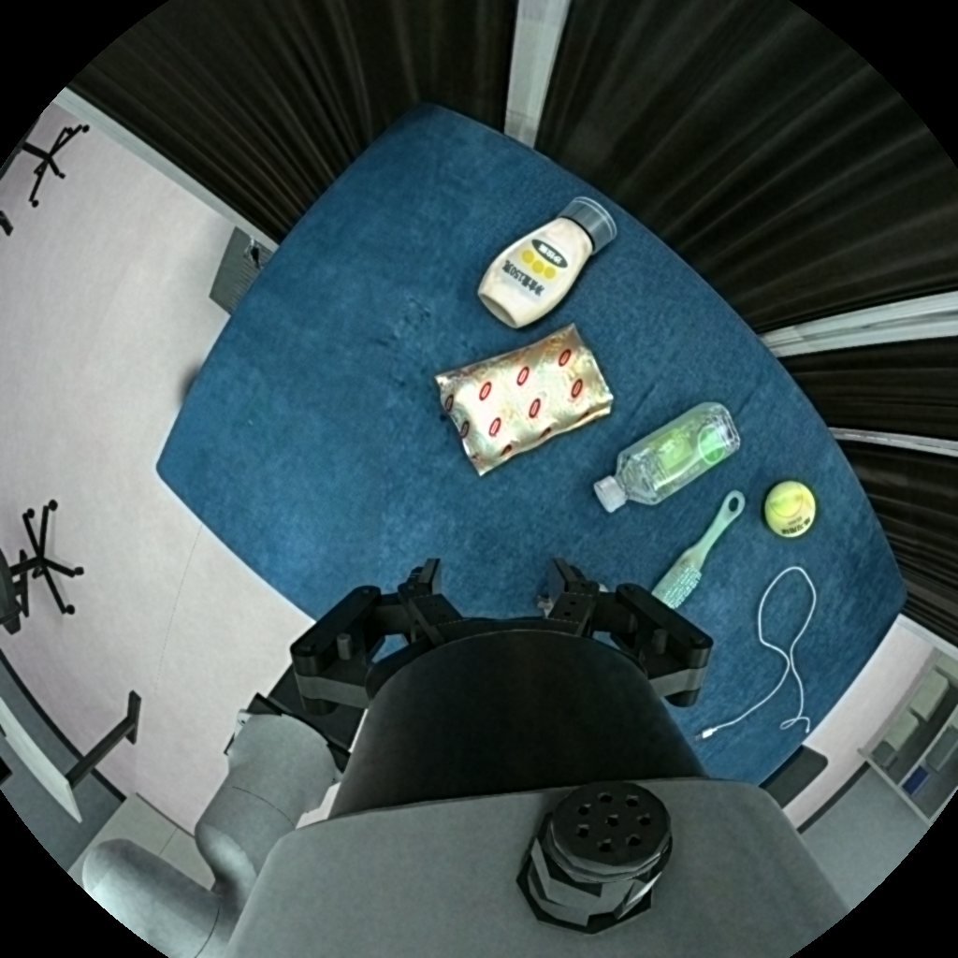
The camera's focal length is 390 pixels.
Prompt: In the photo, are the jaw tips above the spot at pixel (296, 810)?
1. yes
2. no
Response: 1.

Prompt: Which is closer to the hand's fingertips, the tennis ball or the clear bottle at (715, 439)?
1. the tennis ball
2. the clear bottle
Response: 2.

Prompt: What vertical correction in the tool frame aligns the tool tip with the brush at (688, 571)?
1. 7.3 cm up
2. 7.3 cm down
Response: 2.

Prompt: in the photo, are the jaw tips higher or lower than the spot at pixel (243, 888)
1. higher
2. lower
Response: 1.

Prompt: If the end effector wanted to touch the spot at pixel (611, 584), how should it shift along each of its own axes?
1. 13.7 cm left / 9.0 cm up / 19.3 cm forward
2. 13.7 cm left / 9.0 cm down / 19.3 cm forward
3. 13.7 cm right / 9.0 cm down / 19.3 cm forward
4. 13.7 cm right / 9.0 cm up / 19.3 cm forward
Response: 3.

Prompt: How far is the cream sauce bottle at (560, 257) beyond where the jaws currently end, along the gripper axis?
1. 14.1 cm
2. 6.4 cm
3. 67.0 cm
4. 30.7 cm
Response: 1.

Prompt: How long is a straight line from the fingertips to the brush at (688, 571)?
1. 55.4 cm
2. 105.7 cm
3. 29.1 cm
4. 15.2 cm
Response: 3.

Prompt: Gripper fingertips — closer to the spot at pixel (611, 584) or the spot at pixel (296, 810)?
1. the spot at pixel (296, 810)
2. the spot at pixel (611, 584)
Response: 2.

